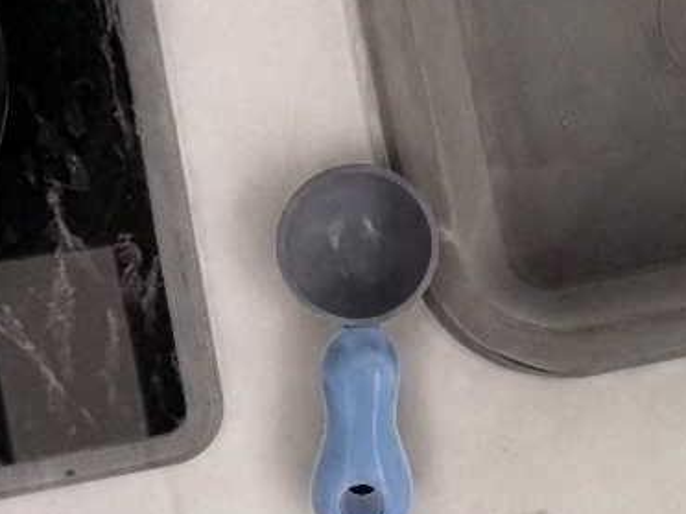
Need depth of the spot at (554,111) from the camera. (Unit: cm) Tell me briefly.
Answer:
I'd estimate 26.2 centimetres.
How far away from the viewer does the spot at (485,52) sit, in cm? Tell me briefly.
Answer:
About 26.4 centimetres.
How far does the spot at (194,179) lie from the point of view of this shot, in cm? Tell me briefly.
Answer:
Around 20.5 centimetres.
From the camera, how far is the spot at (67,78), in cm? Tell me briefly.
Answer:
Its depth is about 20.3 centimetres.
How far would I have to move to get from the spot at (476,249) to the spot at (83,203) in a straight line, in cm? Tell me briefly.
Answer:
Around 10.1 centimetres, point to point.
